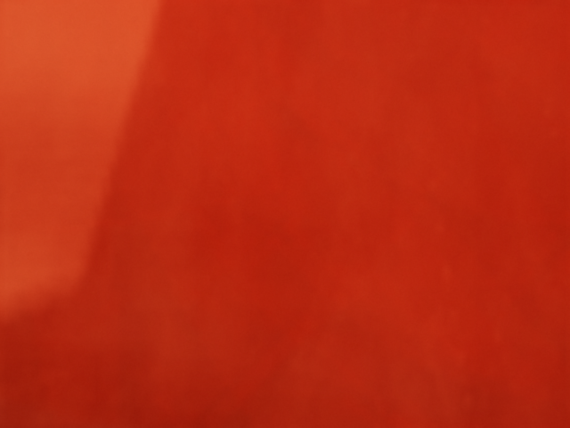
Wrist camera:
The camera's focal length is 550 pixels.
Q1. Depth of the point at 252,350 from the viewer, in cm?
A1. Maybe 6.1 centimetres.

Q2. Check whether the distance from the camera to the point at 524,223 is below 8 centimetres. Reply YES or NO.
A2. YES

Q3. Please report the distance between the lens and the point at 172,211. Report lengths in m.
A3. About 0.066 metres.

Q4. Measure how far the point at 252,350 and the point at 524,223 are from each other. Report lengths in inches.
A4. About 1.3 inches.

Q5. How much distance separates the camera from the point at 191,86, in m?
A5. 0.074 metres.

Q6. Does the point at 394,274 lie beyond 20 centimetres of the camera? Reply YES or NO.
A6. NO

